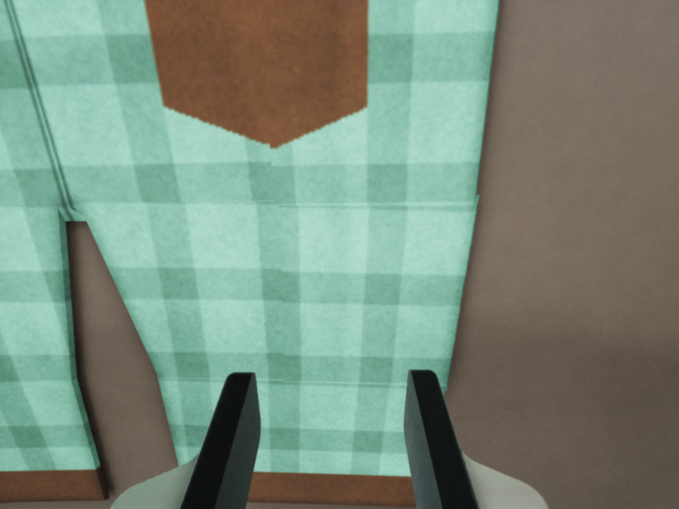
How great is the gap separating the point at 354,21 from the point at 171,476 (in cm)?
12.8

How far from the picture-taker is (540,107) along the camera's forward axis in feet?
0.461

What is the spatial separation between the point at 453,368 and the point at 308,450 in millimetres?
80

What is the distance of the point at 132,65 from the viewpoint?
0.130 metres

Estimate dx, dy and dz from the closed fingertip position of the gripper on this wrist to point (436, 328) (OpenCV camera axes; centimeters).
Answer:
(4.2, -0.5, 6.6)

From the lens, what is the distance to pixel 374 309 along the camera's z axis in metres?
0.167

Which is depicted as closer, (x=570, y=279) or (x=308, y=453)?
(x=570, y=279)

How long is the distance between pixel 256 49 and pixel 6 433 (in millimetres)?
209

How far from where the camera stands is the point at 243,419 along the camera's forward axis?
87 millimetres

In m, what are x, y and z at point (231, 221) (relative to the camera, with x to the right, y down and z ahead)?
(-0.040, -0.012, 0.151)

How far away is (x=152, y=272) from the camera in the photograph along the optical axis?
160 mm

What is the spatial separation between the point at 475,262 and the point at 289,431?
116 millimetres

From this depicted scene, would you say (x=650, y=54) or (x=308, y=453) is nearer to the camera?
(x=650, y=54)

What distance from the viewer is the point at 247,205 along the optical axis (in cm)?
14.9

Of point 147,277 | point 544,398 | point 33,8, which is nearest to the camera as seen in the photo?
point 33,8

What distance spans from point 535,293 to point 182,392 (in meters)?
0.160

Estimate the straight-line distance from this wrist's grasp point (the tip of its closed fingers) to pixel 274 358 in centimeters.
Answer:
7.7

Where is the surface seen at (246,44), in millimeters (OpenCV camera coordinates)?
(-29, -66, 128)

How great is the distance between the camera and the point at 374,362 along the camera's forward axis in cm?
17.7

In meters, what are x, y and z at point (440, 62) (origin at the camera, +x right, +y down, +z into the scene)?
(0.032, -0.061, 0.130)

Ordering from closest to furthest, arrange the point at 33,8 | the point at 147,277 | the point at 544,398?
the point at 33,8 < the point at 147,277 < the point at 544,398

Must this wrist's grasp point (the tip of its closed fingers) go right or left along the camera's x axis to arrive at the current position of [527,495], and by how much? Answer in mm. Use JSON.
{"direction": "right", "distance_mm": 35}

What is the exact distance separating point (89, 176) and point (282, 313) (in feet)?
0.283

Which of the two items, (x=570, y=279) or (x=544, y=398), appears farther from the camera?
(x=544, y=398)

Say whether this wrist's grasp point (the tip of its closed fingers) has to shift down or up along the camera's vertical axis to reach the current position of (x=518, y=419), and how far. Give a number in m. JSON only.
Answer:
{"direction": "down", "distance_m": 0.044}

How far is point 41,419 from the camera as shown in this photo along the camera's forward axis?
190 millimetres

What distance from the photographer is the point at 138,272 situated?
159 millimetres
